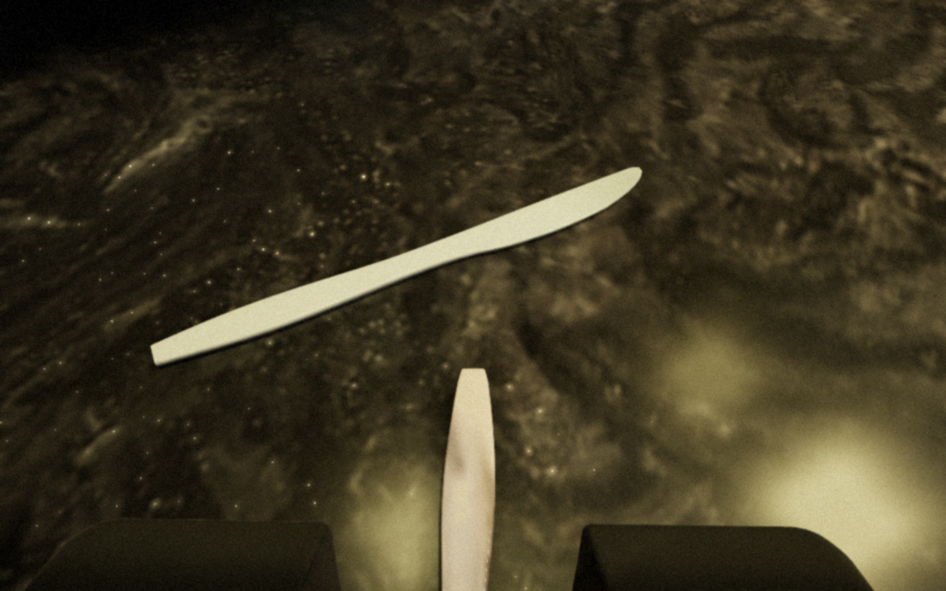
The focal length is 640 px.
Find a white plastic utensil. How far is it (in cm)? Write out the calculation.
Location: (263, 320)
Opposite edges: (153, 357), (636, 184)
Size in pixels = sqrt((636 - 153)**2 + (357 - 184)**2) = 513 px
True size ~ 18.3 cm
Depth = focal length * true size / size in pixels = 640 * 18.3 / 513 = 22.8 cm
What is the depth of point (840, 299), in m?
0.224
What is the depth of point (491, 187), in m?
0.251
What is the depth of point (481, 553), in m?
0.162
